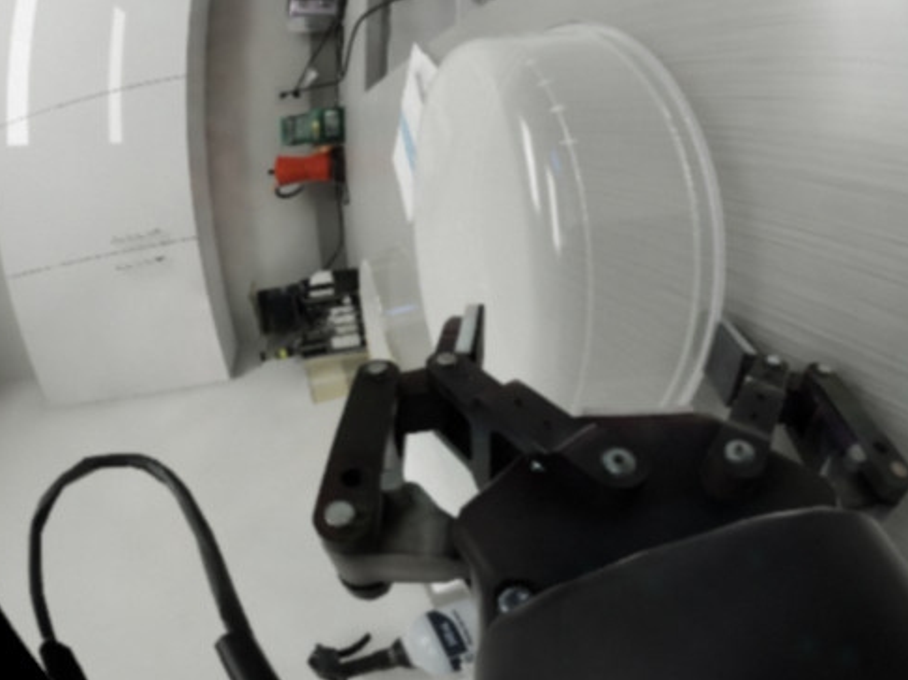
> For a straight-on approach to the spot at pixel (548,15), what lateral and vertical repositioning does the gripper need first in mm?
Left 10mm; up 144mm
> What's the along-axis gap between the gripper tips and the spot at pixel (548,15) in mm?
120mm
